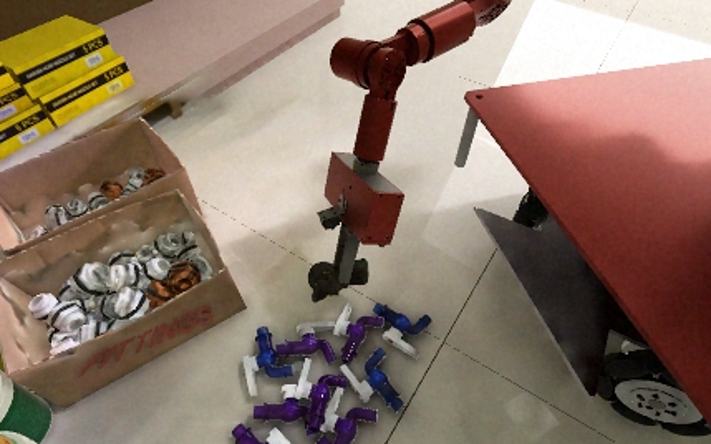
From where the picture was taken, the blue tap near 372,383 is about 57.9cm away.
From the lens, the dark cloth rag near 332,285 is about 61.7cm away.
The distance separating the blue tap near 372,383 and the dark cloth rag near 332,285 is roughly 15.4cm.
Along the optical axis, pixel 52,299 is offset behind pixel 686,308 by 23.7cm.
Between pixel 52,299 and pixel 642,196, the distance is 85.5cm.
